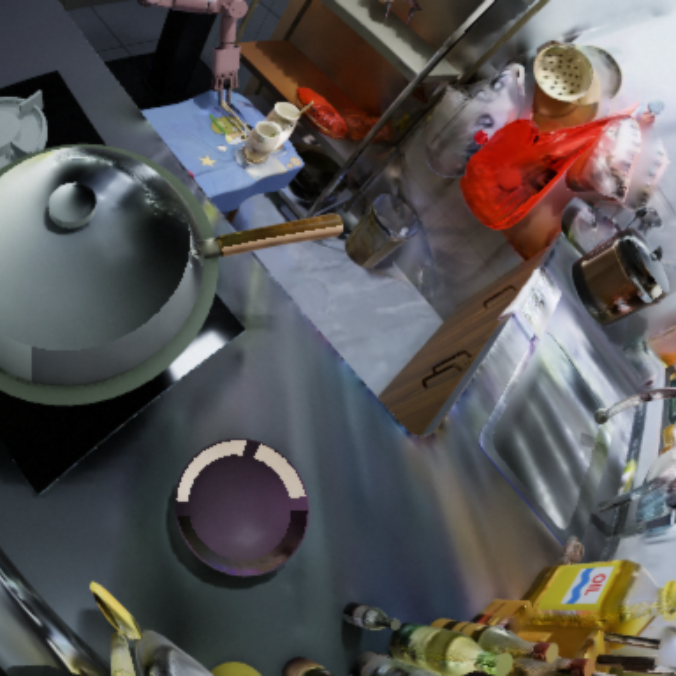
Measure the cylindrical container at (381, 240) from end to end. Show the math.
Physical span ~ 36.6 cm
Edges: (346, 253), (408, 206)
Span in pixels = sqrt((408 - 346)**2 + (253 - 206)**2) = 78 px
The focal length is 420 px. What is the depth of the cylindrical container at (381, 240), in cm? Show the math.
Distance from the camera = focal length * physical span / span in pixels = 420 * 36.6 / 78 = 197.1 cm
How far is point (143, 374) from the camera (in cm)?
39.2
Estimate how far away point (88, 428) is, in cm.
44.5
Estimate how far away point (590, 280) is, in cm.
129.9
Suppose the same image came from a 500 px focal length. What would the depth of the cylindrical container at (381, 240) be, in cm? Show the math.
Distance from the camera = focal length * physical span / span in pixels = 500 * 36.6 / 78 = 234.6 cm
